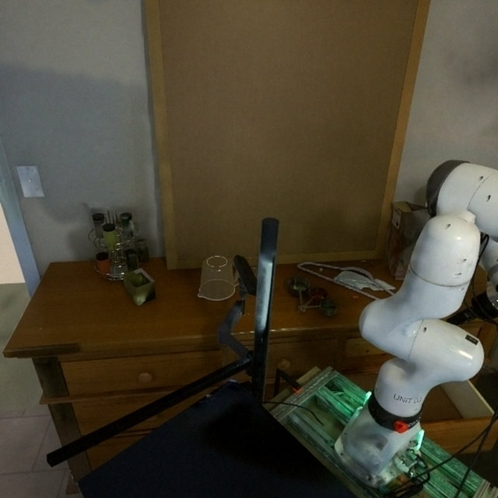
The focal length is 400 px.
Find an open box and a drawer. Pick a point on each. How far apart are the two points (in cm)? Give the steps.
Open box: pixel (140, 290), depth ≈ 137.7 cm
Drawer: pixel (99, 370), depth ≈ 134.4 cm
Offset across the image ≈ 29.5 cm
Depth offset = 137.7 − 134.4 = 3.3 cm
Distance = √(offset across the image² + depth offset²) = √(29.5² + 3.3²) = 29.7 cm
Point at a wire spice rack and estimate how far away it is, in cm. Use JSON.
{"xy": [117, 272], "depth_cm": 156.0}
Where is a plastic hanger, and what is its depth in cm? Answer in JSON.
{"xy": [388, 291], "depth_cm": 149.7}
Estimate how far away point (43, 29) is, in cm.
123.7
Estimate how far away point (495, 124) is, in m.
1.601
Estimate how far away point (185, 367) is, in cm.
139.2
